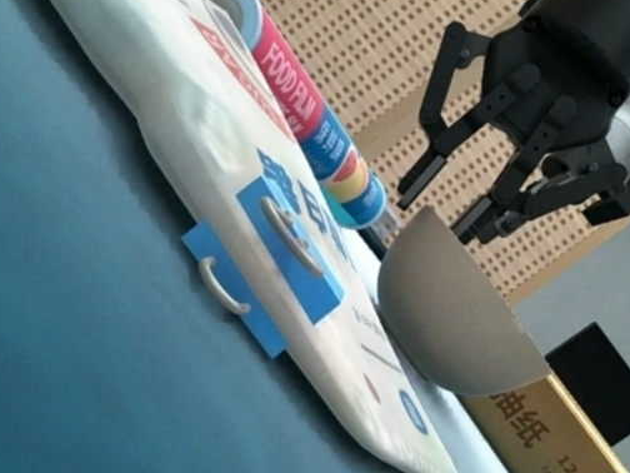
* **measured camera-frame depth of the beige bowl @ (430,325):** 37 centimetres
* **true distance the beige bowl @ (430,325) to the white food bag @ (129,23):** 25 centimetres
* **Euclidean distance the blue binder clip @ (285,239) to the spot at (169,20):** 8 centimetres
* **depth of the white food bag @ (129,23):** 16 centimetres
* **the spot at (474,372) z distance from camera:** 37 centimetres
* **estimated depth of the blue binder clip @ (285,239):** 13 centimetres
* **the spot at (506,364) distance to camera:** 37 centimetres
